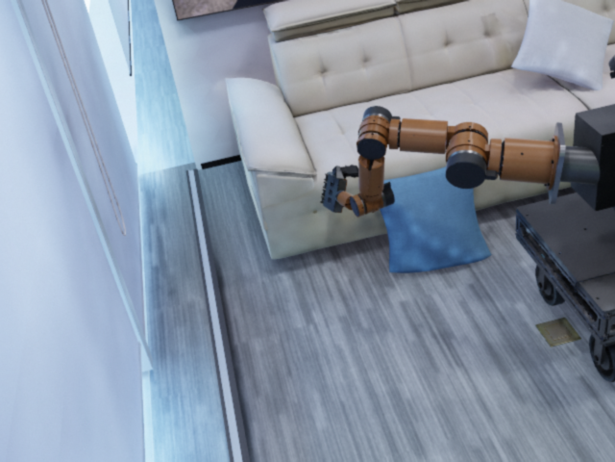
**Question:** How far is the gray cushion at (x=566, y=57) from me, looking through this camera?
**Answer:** 328 centimetres

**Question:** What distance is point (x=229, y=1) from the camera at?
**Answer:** 358 centimetres

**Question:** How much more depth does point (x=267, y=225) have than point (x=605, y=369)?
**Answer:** 67 centimetres

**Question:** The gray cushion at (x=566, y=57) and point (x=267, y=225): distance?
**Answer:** 150 centimetres

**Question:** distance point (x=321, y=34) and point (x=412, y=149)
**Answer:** 136 centimetres

